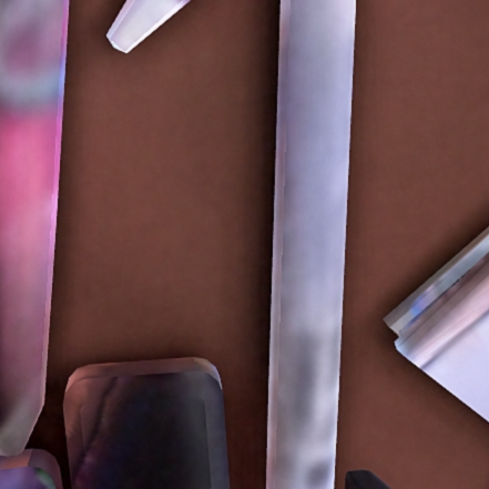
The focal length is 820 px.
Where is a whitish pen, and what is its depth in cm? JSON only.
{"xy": [311, 278], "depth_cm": 12.3}
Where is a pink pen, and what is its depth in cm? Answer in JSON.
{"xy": [31, 159], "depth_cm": 12.1}
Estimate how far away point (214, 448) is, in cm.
12.6
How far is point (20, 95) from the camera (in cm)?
11.9
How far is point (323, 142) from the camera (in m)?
0.12
